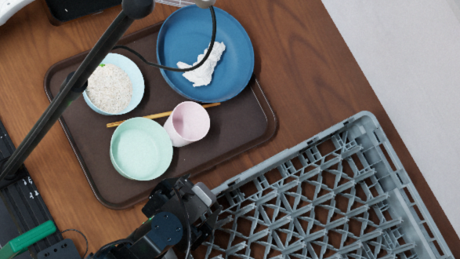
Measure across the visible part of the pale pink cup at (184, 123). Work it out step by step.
Physical size ≈ 8.2 cm
Edge pixels: (167, 133), (206, 112)
Size in pixels = √((206 - 167)² + (133 - 112)²) = 44 px
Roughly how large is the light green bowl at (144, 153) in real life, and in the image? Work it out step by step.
Physical size ≈ 11.6 cm
Edge pixels: (141, 117), (141, 180)
Size in pixels = 180 - 117 = 63 px
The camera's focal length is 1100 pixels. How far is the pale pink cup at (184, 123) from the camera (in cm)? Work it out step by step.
Distance = focal length · physical size / size in pixels = 1100 · 8.2 / 44 = 205.0 cm
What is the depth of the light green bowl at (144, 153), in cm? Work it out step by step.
Distance = focal length · physical size / size in pixels = 1100 · 11.6 / 63 = 202.5 cm
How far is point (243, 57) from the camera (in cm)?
218.4
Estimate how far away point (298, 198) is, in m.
2.128
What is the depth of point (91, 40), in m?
2.108
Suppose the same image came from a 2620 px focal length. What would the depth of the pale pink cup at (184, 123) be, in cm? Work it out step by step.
Distance = focal length · physical size / size in pixels = 2620 · 8.2 / 44 = 488.3 cm
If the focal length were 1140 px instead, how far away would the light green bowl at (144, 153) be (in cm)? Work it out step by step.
Distance = focal length · physical size / size in pixels = 1140 · 11.6 / 63 = 209.9 cm
